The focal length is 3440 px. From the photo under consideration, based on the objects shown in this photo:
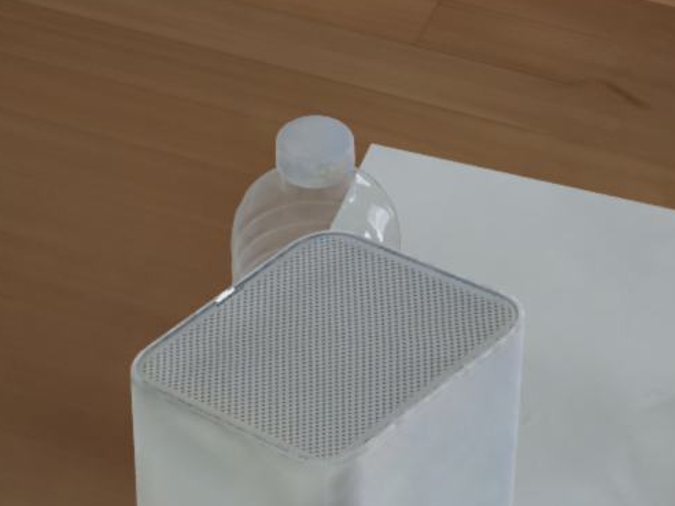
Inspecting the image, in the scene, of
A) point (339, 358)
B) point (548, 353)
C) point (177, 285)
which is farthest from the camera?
point (177, 285)

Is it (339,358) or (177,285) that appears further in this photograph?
(177,285)

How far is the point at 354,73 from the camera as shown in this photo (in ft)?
8.169

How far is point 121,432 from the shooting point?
2.236 metres

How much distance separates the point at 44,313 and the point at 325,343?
1.191m

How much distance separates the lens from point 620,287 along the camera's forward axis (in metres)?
1.448

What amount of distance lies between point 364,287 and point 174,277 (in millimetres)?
1182

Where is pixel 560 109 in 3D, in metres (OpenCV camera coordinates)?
(0.160, -0.103, 2.461)

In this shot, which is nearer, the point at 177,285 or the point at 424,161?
the point at 424,161

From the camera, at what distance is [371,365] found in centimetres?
112.5

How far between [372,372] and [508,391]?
0.165 ft

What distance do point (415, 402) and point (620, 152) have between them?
133.9 centimetres

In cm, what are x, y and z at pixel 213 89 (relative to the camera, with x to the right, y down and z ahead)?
(-8.9, -11.8, 247.8)

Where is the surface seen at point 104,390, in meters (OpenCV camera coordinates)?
(-0.153, 0.090, 2.264)

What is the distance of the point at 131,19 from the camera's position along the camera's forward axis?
8.315ft

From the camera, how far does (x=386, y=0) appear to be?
254.8cm

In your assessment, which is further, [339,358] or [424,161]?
[424,161]

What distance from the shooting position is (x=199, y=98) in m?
2.471

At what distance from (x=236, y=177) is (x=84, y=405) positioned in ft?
0.783

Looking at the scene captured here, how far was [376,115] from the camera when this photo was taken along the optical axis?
2456mm

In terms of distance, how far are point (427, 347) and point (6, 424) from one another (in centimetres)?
114.4

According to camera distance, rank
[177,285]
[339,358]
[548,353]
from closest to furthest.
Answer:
[339,358] → [548,353] → [177,285]

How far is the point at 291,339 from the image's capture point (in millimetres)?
1146
